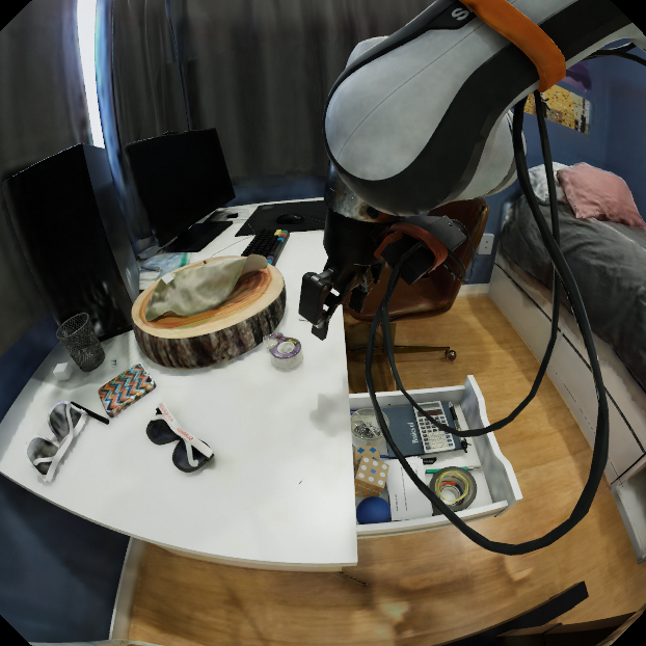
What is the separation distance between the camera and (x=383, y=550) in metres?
0.788

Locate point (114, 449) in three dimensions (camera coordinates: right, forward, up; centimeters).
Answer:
(-31.9, 35.1, -19.4)

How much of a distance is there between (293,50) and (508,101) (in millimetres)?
1513

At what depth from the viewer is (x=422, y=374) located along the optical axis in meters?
1.441

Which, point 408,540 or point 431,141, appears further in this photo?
point 408,540

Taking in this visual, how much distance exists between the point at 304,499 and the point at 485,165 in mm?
358

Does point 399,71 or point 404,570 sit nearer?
point 399,71

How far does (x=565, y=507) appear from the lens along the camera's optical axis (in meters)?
0.752

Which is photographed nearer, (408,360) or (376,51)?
(376,51)

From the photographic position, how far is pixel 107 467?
0.324 metres

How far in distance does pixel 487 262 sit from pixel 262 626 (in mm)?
2291

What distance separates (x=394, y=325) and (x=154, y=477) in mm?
1162

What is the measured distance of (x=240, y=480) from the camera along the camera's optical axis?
1.073 feet

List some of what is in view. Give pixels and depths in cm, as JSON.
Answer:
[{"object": "tall black box", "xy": [56, 199], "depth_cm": 37.8}, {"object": "wire pen cup", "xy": [98, 356], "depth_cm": 49.8}, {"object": "small tape dispenser", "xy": [285, 343], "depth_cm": 50.1}, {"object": "large black monitor", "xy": [163, 179], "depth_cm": 79.0}, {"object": "grey-green cloth", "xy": [220, 280], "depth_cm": 52.5}]

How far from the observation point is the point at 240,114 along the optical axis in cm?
119.1

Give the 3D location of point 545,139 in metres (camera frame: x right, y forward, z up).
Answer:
(0.102, 0.091, 0.084)

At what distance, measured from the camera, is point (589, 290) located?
0.940 metres

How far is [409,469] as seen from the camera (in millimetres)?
172
